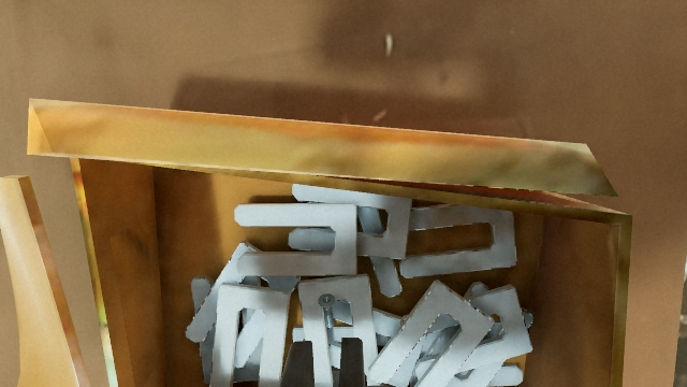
distance from camera to the u-shaped packer at (442, 296)?
A. 110 mm
B. 199 mm
B

I want to know how far the single screw at (327, 309) is from the camera.
A. 516 mm
B. 324 mm
C. 203 mm
D. 821 mm
C

which is nearer, pixel (268, 147) or pixel (581, 290)
A. pixel (268, 147)
B. pixel (581, 290)
A

